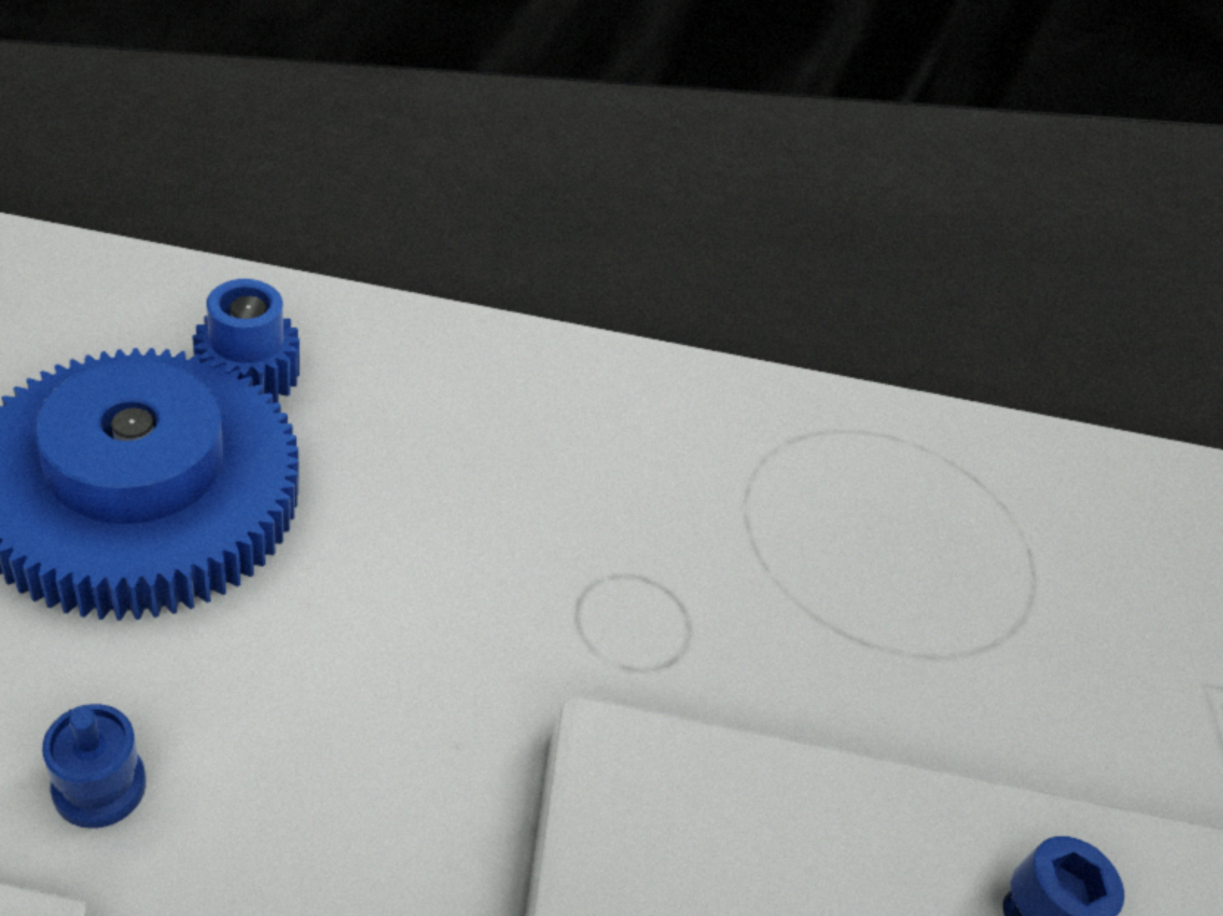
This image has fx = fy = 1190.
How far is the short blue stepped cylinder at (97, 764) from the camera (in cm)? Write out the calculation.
Physical size ≈ 1.4 cm
Endpoints: (48, 774), (140, 756)
Size in pixels = √((140 − 48)² + (774 − 756)²) = 94 px
Distance = focal length × physical size / size in pixels = 1190 × 1.4 / 94 = 17.7 cm
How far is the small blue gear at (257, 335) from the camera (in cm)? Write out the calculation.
Physical size ≈ 2.3 cm
Endpoints: (206, 307), (299, 358)
Size in pixels = √((299 − 206)² + (358 − 307)²) = 106 px
Distance = focal length × physical size / size in pixels = 1190 × 2.3 / 106 = 25.8 cm
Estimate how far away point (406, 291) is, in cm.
30.2
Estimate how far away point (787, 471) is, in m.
0.261
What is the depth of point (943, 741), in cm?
21.8
